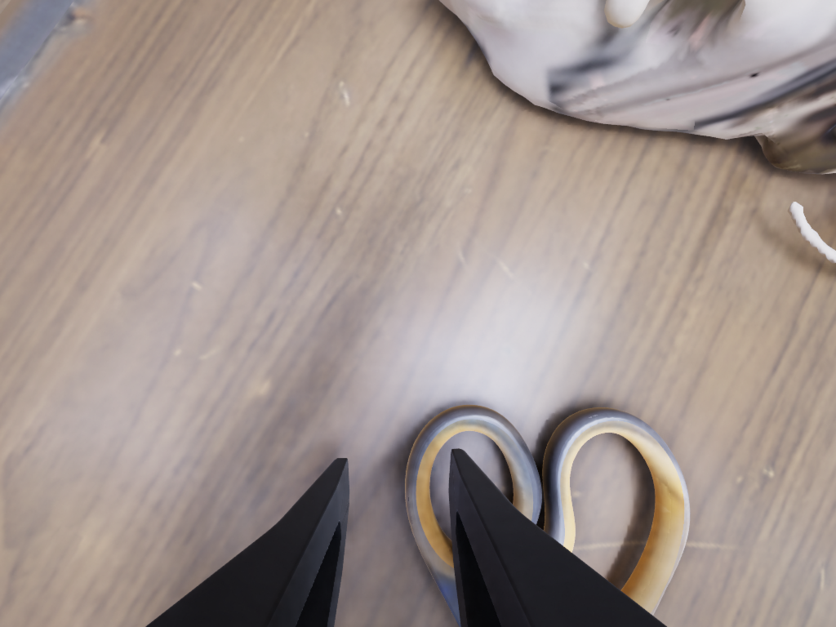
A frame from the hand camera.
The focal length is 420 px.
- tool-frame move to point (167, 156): left by 79mm / up by 75mm / forward by 69mm
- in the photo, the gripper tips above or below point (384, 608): above
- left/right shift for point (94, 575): left by 94mm
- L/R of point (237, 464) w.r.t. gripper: left
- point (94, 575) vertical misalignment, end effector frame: down by 43mm
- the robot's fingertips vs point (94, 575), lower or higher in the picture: higher
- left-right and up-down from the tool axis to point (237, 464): left by 52mm / down by 15mm
